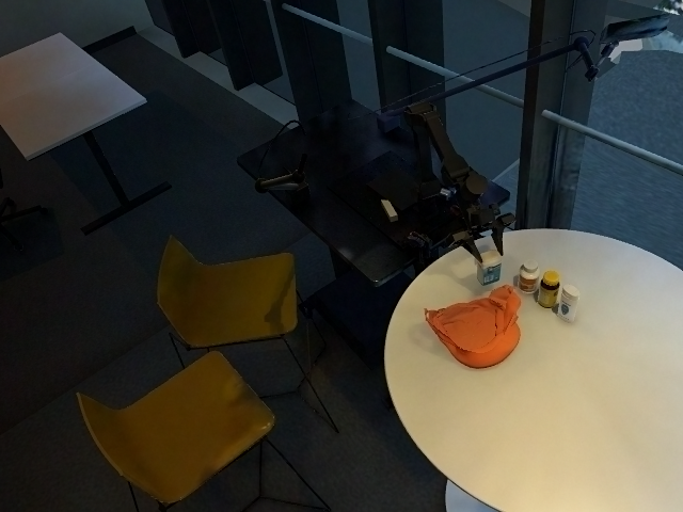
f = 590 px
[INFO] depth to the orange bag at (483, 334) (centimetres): 158
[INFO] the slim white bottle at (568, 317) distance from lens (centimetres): 155
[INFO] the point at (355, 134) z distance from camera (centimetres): 242
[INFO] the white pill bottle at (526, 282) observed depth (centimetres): 162
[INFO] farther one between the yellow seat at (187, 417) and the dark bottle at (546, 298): yellow seat
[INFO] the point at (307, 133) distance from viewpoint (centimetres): 247
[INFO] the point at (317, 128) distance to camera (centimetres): 249
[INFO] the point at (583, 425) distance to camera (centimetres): 137
